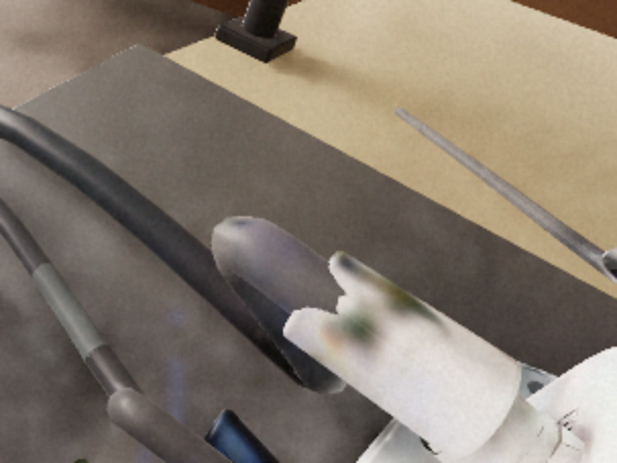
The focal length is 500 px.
The picture puts the spot at (306,162) at a depth of 29.7 cm.
The spot at (108,235) sits 19.5 cm from the camera.
The vector from the spot at (306,162) to the spot at (204,364) has a length of 15.2 cm.
The distance between the camera and the spot at (204,364) comes out to 17.5 cm.
In camera coordinates, the spot at (147,103) has a depth of 27.9 cm.
Of the spot at (416,331) and the spot at (605,343), the one with the larger depth is the spot at (605,343).
